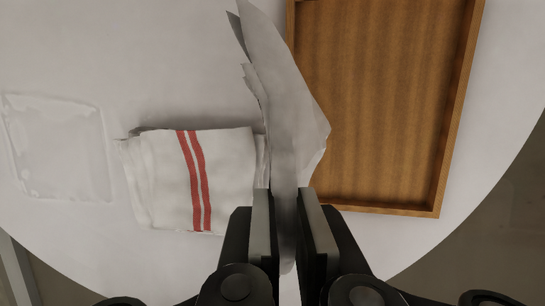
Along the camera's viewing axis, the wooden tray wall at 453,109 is 9.5in out.
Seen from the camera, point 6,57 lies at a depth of 13.3in.
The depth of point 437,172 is 10.4in.
